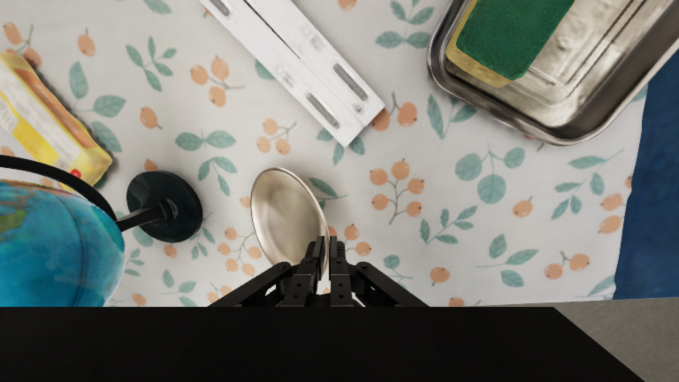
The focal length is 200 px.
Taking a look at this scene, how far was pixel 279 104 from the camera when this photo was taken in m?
0.234

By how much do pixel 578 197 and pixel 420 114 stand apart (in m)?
0.202

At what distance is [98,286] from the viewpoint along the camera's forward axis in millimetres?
157

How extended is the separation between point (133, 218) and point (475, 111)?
0.398 m

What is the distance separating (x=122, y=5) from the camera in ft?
0.729

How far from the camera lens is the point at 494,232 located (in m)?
0.251

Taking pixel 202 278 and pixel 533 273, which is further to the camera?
pixel 202 278

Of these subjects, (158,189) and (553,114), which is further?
(158,189)

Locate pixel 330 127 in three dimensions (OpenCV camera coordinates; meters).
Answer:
(-0.010, -0.067, 0.218)

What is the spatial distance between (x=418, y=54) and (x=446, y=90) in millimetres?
49

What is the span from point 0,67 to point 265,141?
0.986ft

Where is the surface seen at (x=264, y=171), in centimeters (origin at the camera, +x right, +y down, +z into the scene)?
(-8.5, -2.2, 23.2)

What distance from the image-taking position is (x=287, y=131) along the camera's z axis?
24.2 cm

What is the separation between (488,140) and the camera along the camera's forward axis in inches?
8.78

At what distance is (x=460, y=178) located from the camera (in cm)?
23.7

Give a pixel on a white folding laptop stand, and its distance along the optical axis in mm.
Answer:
(316, 73), 205 mm

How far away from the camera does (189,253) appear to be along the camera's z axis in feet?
1.005

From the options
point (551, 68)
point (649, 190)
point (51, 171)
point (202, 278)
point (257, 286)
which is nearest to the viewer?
point (257, 286)
